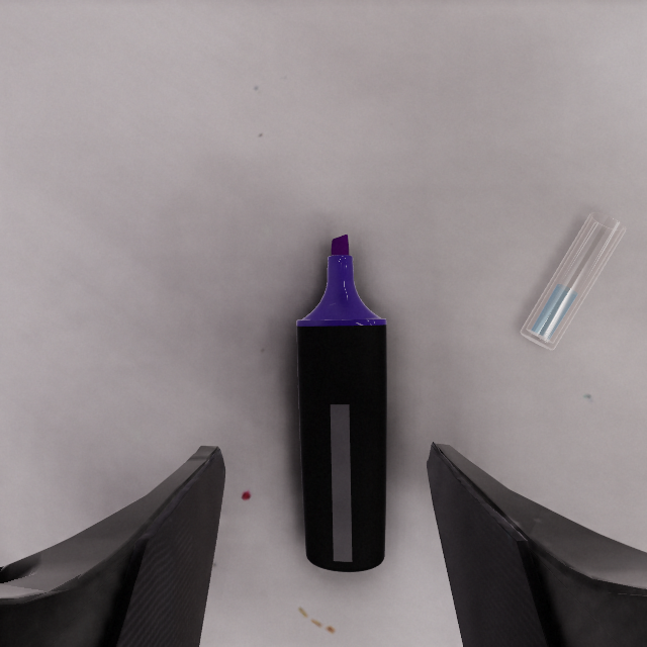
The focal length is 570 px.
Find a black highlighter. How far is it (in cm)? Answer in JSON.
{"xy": [347, 494], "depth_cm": 16.7}
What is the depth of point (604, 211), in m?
0.17
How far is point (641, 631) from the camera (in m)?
0.05
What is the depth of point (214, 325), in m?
0.19
